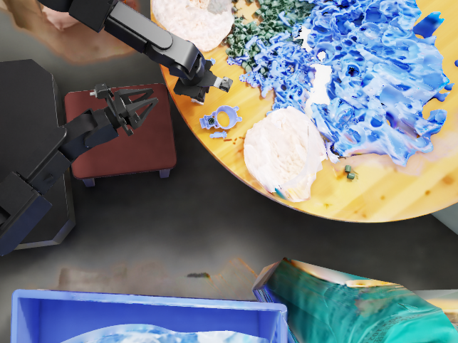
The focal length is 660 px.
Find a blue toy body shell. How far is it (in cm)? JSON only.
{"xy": [232, 123], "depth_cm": 169.9}
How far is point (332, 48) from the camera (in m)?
1.712
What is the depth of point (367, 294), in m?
1.919
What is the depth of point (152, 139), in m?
2.126
